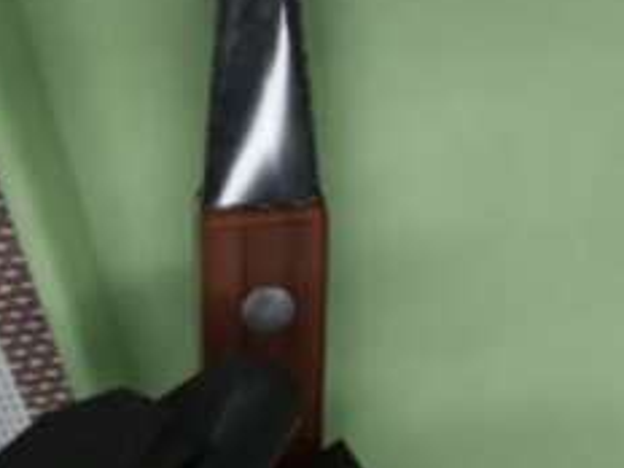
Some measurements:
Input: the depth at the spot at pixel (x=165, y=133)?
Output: 4.8 in
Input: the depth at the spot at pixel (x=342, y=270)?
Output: 5.2 in
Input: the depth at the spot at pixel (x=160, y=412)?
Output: 3.6 in
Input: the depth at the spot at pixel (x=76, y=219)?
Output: 4.8 in
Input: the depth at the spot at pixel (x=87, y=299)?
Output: 4.9 in
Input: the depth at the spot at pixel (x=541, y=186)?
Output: 5.0 in
